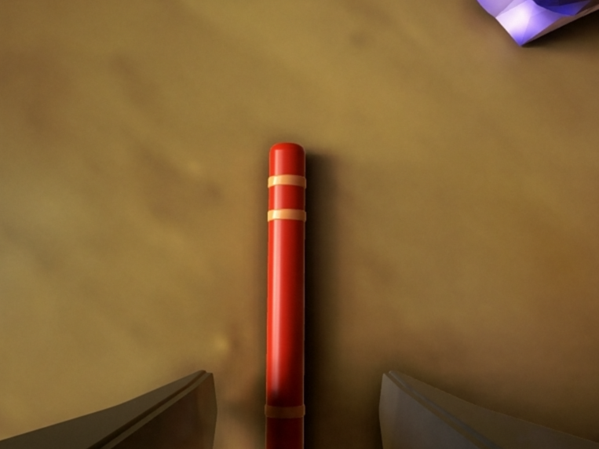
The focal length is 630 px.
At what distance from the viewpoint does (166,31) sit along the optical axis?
13.5cm

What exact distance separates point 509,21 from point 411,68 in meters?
0.022

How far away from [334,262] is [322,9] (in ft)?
0.180

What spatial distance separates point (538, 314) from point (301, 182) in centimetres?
5.5

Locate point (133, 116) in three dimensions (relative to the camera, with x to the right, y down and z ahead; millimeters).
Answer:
(-35, -23, 132)

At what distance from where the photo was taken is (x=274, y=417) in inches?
4.59

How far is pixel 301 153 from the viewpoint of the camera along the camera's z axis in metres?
0.125

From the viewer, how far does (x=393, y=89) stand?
0.133 m

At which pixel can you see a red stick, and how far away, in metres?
(291, 188), 0.122 metres

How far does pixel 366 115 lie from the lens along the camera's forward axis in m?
0.132

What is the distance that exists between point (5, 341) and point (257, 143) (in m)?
0.065

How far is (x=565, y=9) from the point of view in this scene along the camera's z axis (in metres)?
0.117

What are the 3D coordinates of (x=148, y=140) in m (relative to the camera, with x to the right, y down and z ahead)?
(-0.032, -0.018, 0.132)

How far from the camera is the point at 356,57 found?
13.4cm

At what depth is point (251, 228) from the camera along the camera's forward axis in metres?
0.129
